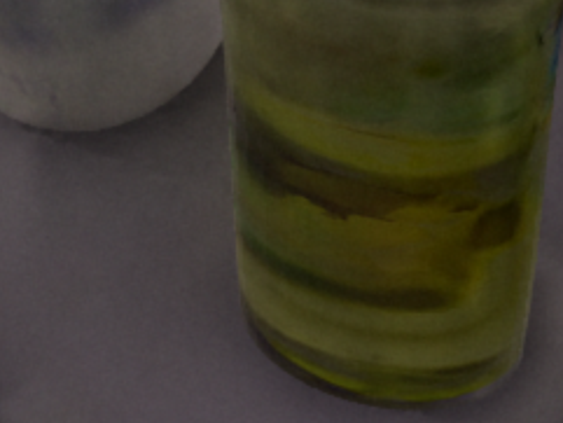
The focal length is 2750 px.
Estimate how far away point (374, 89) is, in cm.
56.3
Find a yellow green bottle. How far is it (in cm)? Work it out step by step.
Position in the image: (409, 162)
Opposite edges: (227, 103), (553, 103)
Size in pixels = 553 - 227 = 326 px
Physical size: about 7.4 cm
Distance = focal length * physical size / size in pixels = 2750 * 7.4 / 326 = 62.4 cm
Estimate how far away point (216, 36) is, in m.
0.734
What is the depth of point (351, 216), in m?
0.615
